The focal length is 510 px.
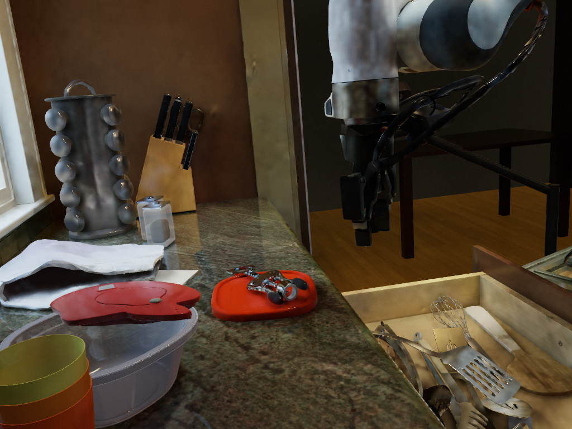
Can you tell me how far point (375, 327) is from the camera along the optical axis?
1.01 m

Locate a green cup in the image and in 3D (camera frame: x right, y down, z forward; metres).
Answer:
(22,378), at (-0.222, 0.138, 0.426)

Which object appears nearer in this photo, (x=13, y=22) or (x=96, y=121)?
(x=96, y=121)

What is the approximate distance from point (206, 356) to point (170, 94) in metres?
1.01

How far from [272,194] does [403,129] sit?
97.0 cm

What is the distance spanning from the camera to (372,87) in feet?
2.09

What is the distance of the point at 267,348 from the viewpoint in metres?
0.63

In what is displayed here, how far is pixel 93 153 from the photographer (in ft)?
3.92

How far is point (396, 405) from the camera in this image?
497 mm

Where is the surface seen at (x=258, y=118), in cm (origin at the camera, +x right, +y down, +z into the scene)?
(-8.2, -28.4, 150.3)

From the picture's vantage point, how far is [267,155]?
5.025 ft

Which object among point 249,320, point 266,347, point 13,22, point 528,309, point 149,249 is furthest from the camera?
point 13,22

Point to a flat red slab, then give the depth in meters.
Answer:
(153, 305), 0.523 meters

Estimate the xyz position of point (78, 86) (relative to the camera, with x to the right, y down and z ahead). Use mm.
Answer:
(-579, -358, 1414)

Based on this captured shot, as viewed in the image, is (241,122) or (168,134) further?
(241,122)

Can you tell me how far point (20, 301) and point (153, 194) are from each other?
0.61 m

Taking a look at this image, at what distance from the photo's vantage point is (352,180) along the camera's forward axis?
647 millimetres

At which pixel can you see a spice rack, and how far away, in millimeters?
(96, 196), 1217 millimeters

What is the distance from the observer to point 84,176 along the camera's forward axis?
47.12 inches

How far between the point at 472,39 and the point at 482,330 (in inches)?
23.17

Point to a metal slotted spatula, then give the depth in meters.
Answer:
(460,362), 0.782 meters
